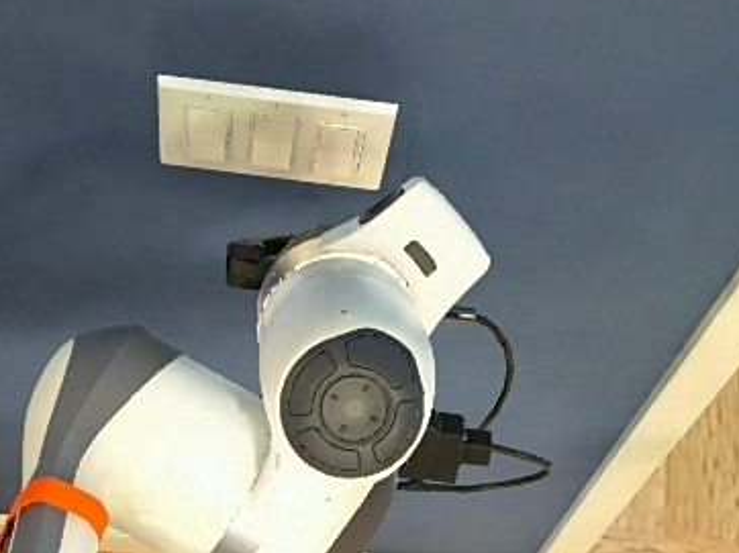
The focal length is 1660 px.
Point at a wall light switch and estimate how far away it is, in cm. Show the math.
Position in the image: (374, 154)
Endpoints: (159, 118), (387, 147)
Size in pixels = sqrt((387 - 159)^2 + (147 - 118)^2) = 230 px
True size: about 16.0 cm
Distance = focal length * true size / size in pixels = 1660 * 16.0 / 230 = 115.5 cm
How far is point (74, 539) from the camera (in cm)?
76.2
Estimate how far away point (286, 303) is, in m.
0.830
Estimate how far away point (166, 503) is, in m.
0.817
